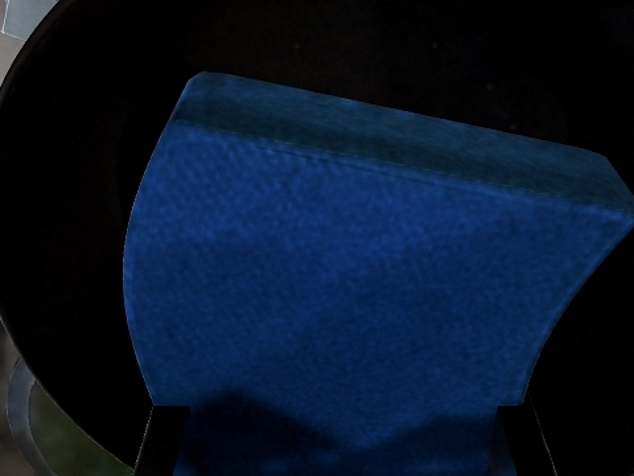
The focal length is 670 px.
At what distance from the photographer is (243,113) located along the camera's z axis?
84 millimetres

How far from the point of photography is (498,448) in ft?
0.352

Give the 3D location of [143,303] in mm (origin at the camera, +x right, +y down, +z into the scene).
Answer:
(-25, 9, 96)

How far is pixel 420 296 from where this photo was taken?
95mm

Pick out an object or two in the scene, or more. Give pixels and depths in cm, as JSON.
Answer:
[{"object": "blue sponge", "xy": [284, 292], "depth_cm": 9.5}]

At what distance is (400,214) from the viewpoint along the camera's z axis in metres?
0.087

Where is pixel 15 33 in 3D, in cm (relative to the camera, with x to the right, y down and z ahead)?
(-8.5, -5.8, 19.1)

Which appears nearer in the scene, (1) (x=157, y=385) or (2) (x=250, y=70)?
(1) (x=157, y=385)

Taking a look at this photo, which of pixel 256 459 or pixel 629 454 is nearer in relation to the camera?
pixel 256 459

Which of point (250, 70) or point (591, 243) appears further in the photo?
point (250, 70)

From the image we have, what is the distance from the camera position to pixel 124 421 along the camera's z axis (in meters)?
0.188

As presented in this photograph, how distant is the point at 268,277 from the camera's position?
0.093 m

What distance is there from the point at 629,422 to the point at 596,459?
1.4 cm

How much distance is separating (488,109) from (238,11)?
2.86 inches

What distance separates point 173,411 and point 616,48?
0.397ft

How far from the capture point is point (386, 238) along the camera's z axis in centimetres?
8.9

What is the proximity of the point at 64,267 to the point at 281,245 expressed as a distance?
108mm

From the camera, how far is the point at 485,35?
6.75 inches
